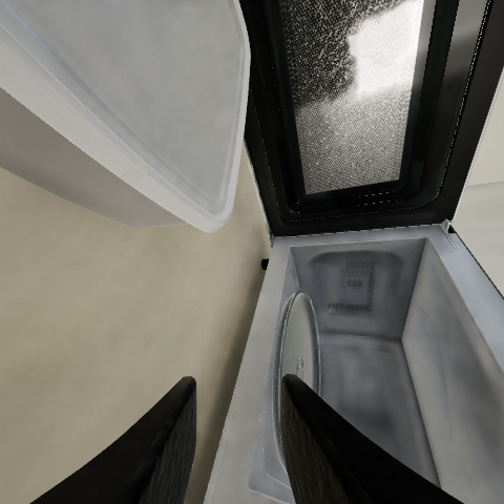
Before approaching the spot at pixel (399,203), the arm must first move 204 millimeters to the right and 115 millimeters up.
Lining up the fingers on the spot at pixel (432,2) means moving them 157 millimeters to the right and 256 millimeters up.
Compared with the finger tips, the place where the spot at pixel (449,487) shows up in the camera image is lower.
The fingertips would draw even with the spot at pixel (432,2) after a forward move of 95 millimeters.
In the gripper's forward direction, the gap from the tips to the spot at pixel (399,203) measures 190 millimeters.
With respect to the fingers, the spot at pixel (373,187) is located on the right.
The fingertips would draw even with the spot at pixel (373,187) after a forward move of 198 millimeters.
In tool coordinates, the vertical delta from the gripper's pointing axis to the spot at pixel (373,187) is 137 millimeters up.
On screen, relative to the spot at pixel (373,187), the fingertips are lower.
